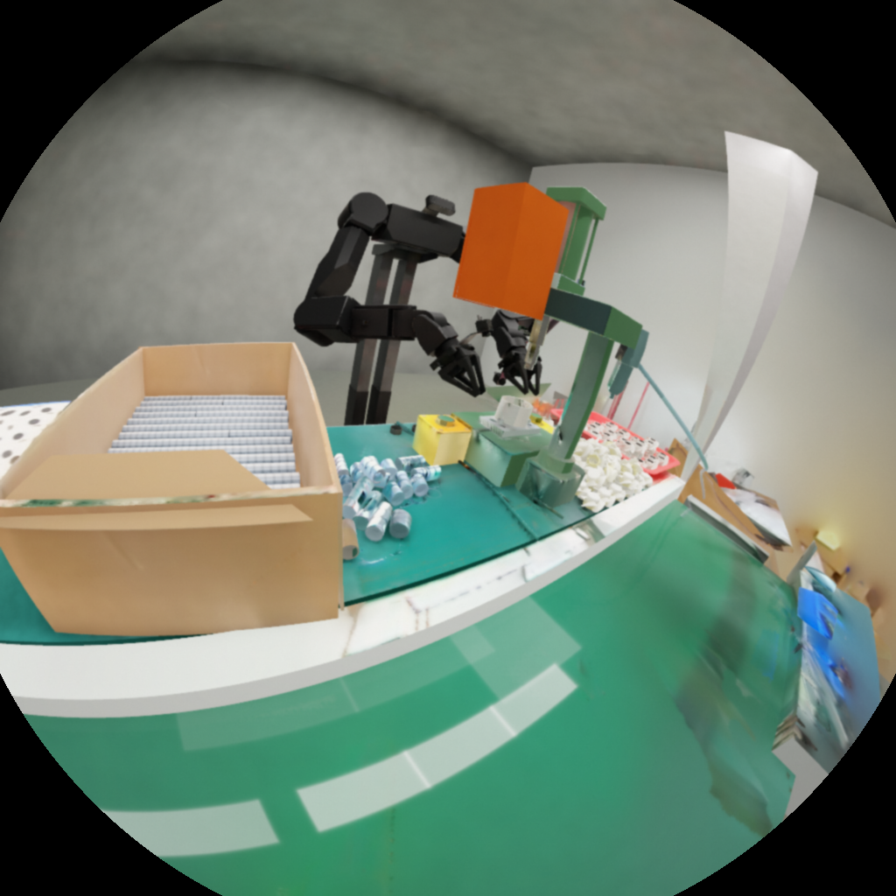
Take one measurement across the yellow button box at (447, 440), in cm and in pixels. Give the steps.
Physical size: about 9.3 cm
Edges: (413, 440), (469, 440)
Size in the image = 469 - 413 = 56 px
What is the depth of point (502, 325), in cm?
85.8
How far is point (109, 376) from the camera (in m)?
0.270
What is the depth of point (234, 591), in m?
0.195
